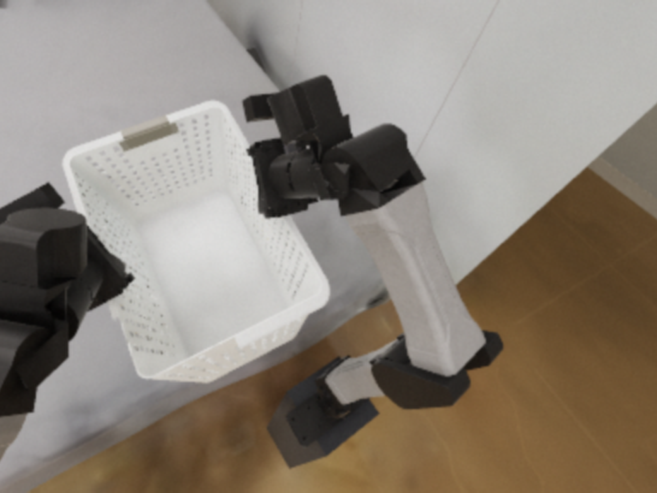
**Question:** Report the depth value at the white laundry basket at (206, 247). No need to be exact. Answer in a sentence.
**Answer:** That's 0.7 metres.

**Question:** Estimate how far from the lens the spot at (194, 452) is. No need to be exact. Tell me briefly.
**Answer:** Roughly 1.1 metres.

**Question:** How far does the camera sit from the spot at (591, 428)? No need to be exact. Tell me briefly.
**Answer:** Roughly 1.5 metres from the viewpoint.

**Question:** Measure how far the white laundry basket at (206, 247) and the spot at (76, 372) are from each other. No need to be exact. Tell me briefly.
**Answer:** approx 0.4 metres

